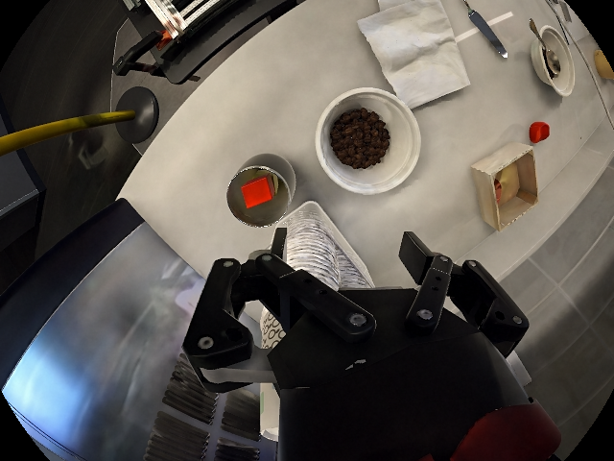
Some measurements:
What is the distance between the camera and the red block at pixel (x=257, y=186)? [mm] 281 mm
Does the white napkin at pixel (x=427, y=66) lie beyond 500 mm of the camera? No
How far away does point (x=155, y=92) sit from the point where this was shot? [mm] 993 mm
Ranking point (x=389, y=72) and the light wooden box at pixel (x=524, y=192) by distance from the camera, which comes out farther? The light wooden box at pixel (x=524, y=192)
